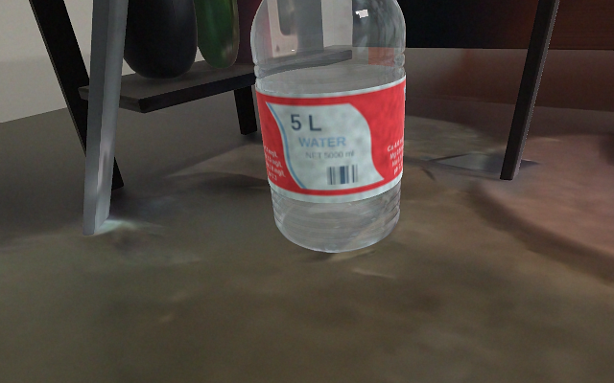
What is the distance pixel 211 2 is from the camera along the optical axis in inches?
22.33

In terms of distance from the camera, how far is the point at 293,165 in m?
0.398

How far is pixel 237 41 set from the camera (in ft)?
2.013

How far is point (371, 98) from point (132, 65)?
380mm

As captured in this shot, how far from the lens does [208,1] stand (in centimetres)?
56.7

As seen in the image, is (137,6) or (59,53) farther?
(59,53)

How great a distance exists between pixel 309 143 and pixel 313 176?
0.037 meters

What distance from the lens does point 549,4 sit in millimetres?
466

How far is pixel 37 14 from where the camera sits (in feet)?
1.729

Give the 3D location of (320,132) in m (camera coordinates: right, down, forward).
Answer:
(0.014, -0.057, 0.369)

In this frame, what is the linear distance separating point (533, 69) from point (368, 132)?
0.948 ft

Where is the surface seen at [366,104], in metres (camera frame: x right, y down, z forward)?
(0.056, -0.083, 0.362)

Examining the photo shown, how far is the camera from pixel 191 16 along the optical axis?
1.770ft

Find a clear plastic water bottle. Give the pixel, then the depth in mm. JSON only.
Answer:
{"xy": [342, 70], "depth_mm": 345}

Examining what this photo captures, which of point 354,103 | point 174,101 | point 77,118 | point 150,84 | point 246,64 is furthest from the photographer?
point 246,64

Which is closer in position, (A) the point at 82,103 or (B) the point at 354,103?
(B) the point at 354,103

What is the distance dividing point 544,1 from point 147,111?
0.507m

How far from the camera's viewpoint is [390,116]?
0.385 m
